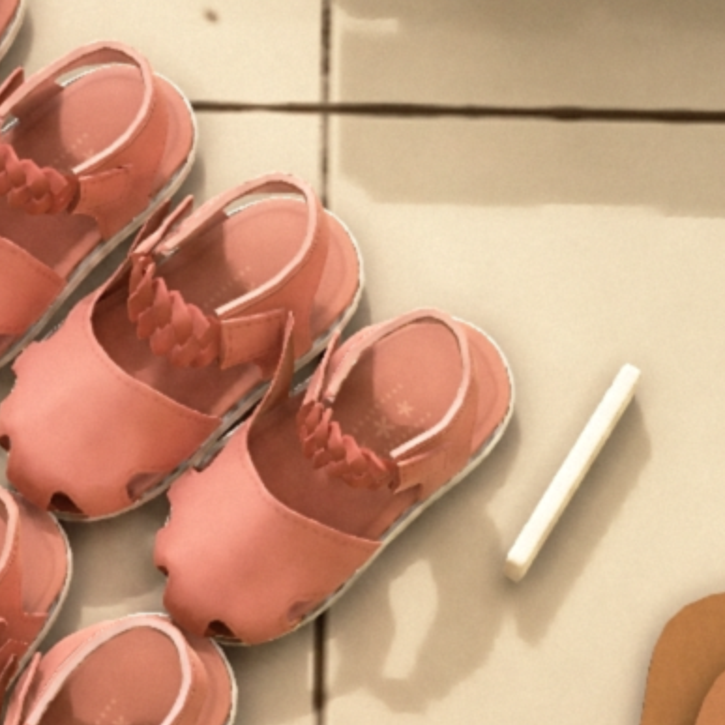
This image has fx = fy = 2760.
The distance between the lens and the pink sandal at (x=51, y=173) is 36.4 inches.
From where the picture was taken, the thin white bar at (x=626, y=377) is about 37.5 inches away.
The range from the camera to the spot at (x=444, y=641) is 37.4 inches.
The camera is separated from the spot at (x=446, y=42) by 40.0 inches.
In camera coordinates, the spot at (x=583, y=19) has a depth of 40.1 inches.
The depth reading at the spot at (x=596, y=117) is 39.6 inches.
